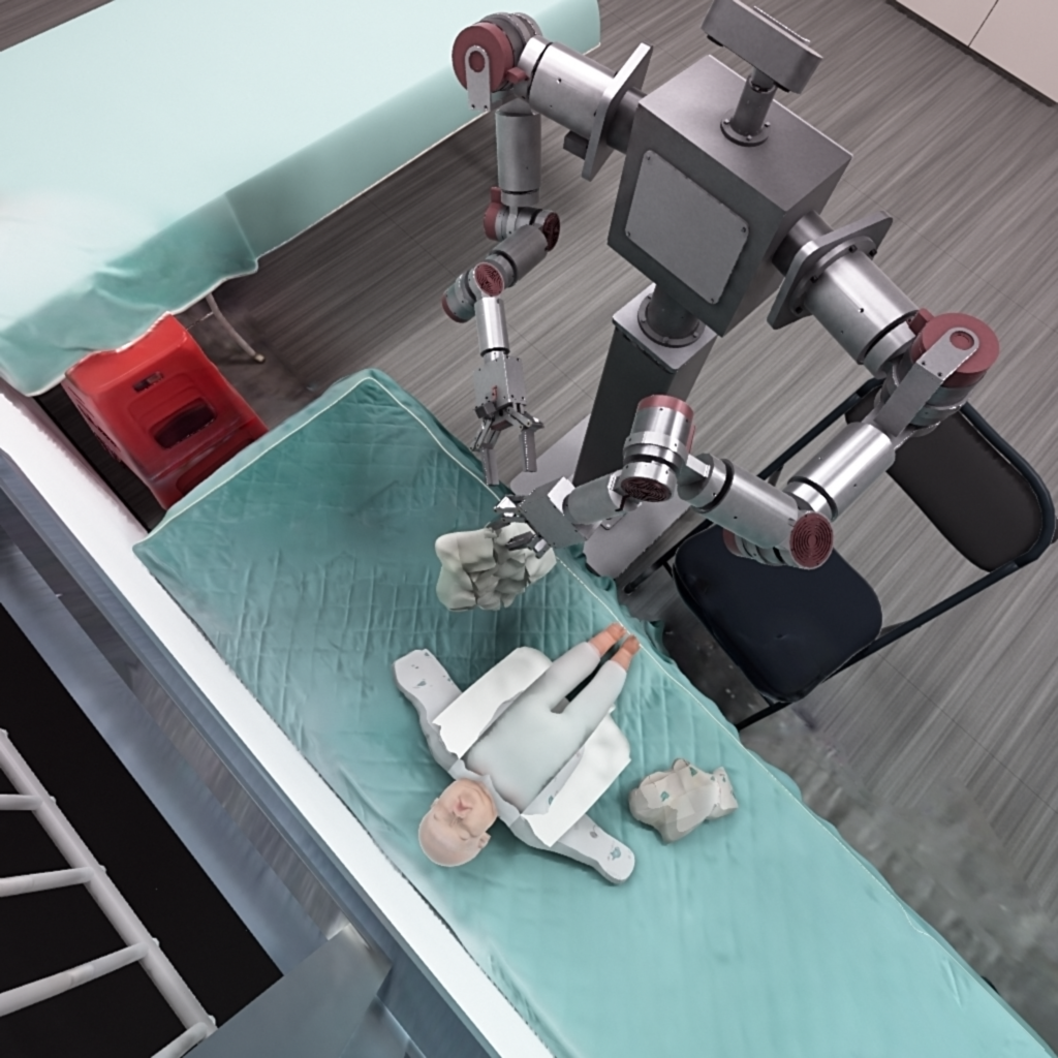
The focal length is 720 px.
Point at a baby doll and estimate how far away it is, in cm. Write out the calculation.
Pixel: (543, 757)
Edges: (429, 747), (629, 753)
Span in the image = √((629 - 429)² + (753 - 747)²) = 200 px
Physical span ≈ 33.8 cm
Distance = focal length · physical span / span in the image = 720 · 33.8 / 200 = 121.7 cm
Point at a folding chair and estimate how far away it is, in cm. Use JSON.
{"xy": [789, 625], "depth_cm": 164.3}
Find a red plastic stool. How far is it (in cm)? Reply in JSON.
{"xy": [169, 348], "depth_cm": 161.2}
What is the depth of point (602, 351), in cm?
238.3
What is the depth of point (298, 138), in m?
1.681
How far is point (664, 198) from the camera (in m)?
1.108
